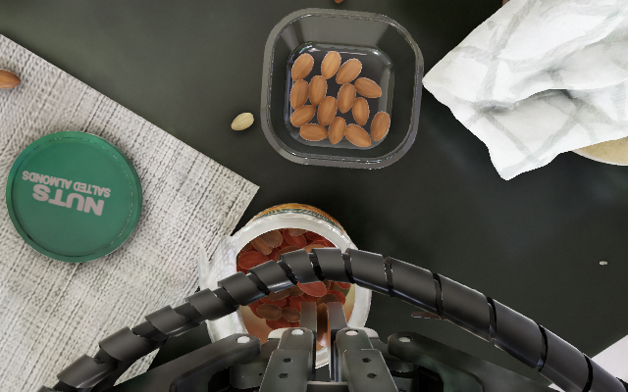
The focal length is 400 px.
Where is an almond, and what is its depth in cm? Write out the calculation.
Pixel: (359, 110)
Endpoints: (360, 97), (360, 125)
Size in the image = 125 - 97 = 28 px
True size: about 1.8 cm
Distance from the camera = focal length * true size / size in the image = 400 * 1.8 / 28 = 25.7 cm
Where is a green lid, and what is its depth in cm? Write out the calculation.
Pixel: (47, 194)
Endpoints: (5, 196), (143, 196)
Size in the image = 143 - 5 = 138 px
True size: about 8.7 cm
Distance from the camera = focal length * true size / size in the image = 400 * 8.7 / 138 = 25.2 cm
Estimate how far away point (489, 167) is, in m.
0.272
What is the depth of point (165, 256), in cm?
27.1
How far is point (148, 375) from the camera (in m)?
0.118
